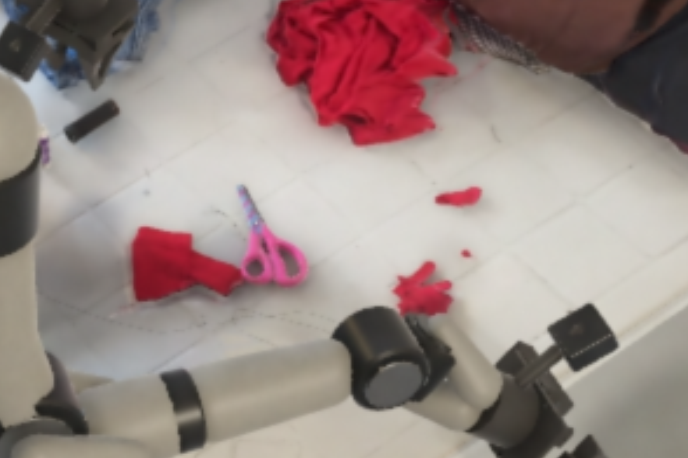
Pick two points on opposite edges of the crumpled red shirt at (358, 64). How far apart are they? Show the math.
Physical size ≈ 16.1 cm
Opposite edges: (309, 91), (443, 18)
Size in pixels = √((443 − 309)² + (91 − 18)²) = 153 px
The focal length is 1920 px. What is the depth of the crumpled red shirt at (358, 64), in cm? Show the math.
Depth = focal length × physical size / size in pixels = 1920 × 16.1 / 153 = 202.0 cm
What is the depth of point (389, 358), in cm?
144.3
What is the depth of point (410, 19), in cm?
192.6
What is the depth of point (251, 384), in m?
1.435
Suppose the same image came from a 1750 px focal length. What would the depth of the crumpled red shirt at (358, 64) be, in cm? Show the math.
Depth = focal length × physical size / size in pixels = 1750 × 16.1 / 153 = 184.2 cm
